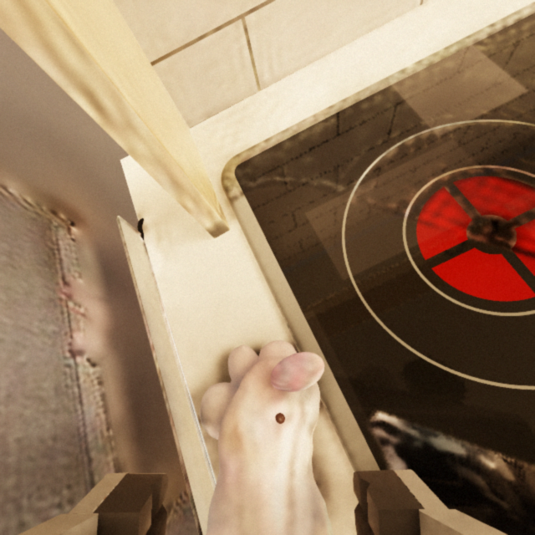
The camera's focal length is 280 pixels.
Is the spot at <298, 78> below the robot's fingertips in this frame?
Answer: no
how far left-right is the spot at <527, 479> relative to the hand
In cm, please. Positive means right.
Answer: 7.8
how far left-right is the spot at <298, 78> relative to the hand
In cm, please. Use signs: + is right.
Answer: 1.9
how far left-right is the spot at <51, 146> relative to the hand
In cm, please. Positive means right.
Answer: -26.8
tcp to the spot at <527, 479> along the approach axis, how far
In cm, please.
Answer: 0.8
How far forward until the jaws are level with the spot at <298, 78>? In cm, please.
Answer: 5.6
